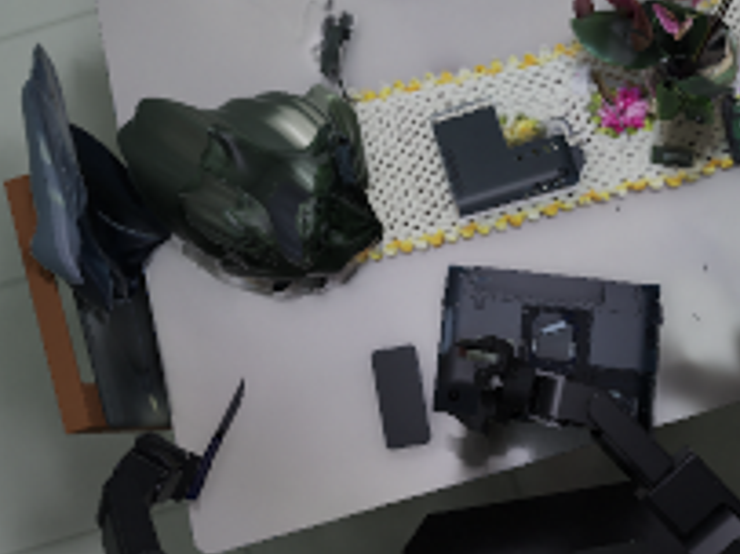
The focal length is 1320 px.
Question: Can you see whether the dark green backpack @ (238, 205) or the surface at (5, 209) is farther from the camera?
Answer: the surface at (5, 209)

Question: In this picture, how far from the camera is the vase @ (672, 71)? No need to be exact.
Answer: 2.0 m

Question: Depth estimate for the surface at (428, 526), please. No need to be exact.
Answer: 2.7 m

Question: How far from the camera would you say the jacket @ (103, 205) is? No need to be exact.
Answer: 2.2 m

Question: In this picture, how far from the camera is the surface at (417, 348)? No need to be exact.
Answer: 2.2 m

